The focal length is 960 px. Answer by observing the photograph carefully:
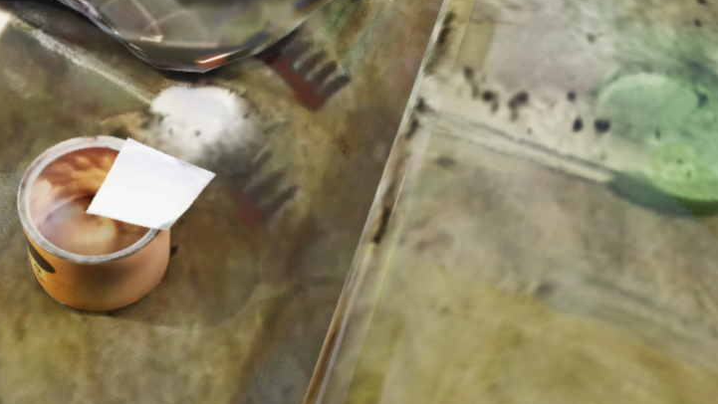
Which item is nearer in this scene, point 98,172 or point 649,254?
point 649,254

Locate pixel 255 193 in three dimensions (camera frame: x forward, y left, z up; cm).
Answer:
(62.1, 6.7, 0.5)

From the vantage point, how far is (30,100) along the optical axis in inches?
24.78

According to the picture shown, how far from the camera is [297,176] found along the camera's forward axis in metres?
0.634

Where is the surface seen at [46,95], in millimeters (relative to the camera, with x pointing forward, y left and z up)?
(634, 208, 71)

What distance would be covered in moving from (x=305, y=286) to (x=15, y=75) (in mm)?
245

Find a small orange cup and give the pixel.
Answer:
[97,260]

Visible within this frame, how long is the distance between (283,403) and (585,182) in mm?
216

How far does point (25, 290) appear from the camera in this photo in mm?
557

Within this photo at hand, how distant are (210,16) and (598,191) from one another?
32.6 cm

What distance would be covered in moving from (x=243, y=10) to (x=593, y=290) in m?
0.359

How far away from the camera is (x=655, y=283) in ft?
1.399

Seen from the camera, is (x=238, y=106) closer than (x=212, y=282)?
No

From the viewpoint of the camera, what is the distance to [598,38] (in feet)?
1.648

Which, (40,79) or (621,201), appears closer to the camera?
(621,201)

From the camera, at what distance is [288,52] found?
2.263 feet

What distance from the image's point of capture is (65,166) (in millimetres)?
560

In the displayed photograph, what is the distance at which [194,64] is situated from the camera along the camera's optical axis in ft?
2.121
